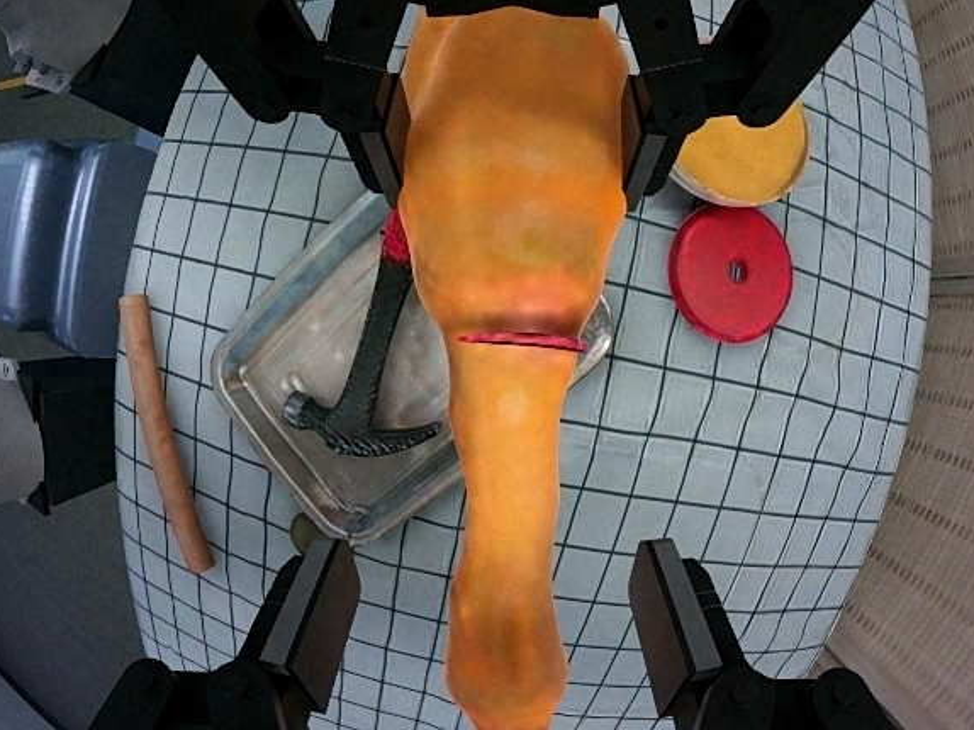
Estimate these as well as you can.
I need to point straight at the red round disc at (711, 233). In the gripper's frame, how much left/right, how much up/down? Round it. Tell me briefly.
Go 14 centimetres to the right and 5 centimetres up.
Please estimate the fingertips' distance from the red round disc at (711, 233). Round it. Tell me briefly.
Around 25 centimetres to the red round disc.
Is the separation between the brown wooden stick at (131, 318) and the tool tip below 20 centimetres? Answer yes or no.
no
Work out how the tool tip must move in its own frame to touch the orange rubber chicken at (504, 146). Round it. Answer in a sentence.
0 centimetres to the right, 9 centimetres up and 4 centimetres forward to get there.
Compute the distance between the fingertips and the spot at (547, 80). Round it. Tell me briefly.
12 centimetres.
